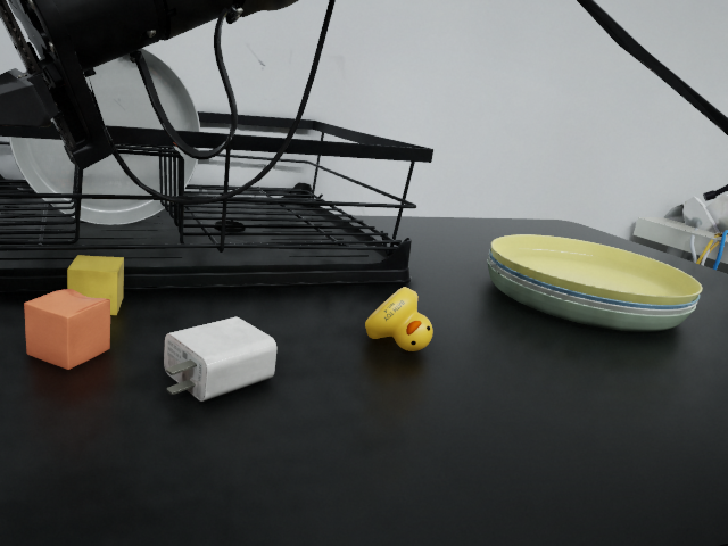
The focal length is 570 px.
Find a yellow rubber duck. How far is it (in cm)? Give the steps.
Position in the image: (403, 320)
Opposite edges: (382, 304), (424, 346)
Span in pixels = √((424 − 382)² + (346 − 304)²) = 59 px
Real span ≈ 4.2 cm
Depth = focal length × real span ÷ span in pixels = 570 × 4.2 ÷ 59 = 40.6 cm
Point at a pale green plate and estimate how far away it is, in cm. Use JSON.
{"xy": [648, 324], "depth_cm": 48.0}
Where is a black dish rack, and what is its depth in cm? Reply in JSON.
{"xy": [364, 141], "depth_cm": 63.4}
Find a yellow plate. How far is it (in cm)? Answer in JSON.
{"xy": [613, 271], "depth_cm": 60.2}
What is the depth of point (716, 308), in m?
0.581
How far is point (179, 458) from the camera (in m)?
0.275
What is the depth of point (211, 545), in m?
0.227
